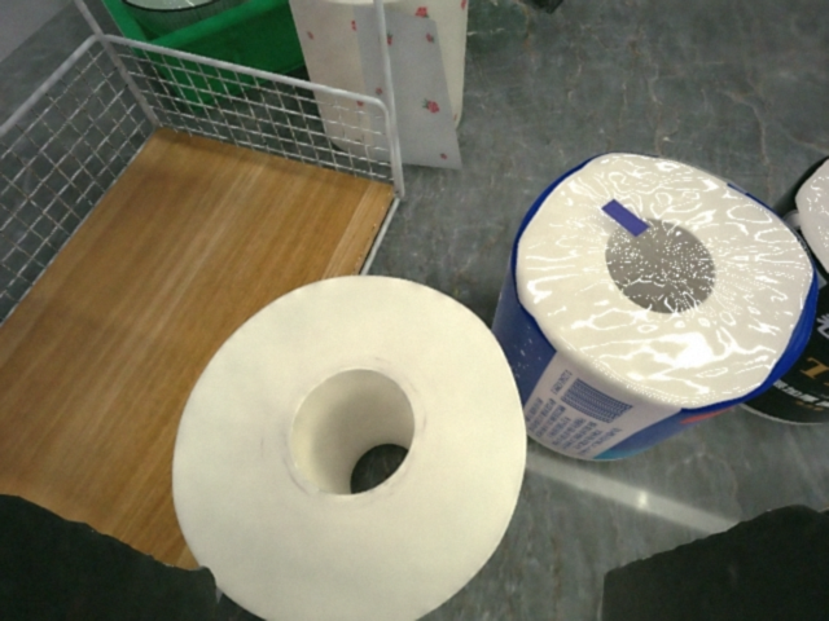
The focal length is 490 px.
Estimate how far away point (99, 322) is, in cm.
28.9
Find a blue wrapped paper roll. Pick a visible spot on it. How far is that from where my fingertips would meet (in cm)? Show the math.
Where the fingertips would meet: at (407, 561), depth ≈ 7.7 cm
Blue wrapped paper roll: at (636, 296), depth ≈ 17.4 cm
Ahead = object depth - fingertip depth = 17.4 - 7.7 = 9.7 cm
Right of the fingertips ≈ 8.0 cm
Down from the fingertips ≈ -4.4 cm
Distance = √(ahead² + right² + down²) = √(9.7² + 8.0² + (-4.4)²) = 13.3 cm
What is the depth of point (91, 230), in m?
0.32
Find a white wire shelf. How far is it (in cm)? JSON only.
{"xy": [398, 180], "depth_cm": 31.9}
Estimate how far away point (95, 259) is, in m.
0.31
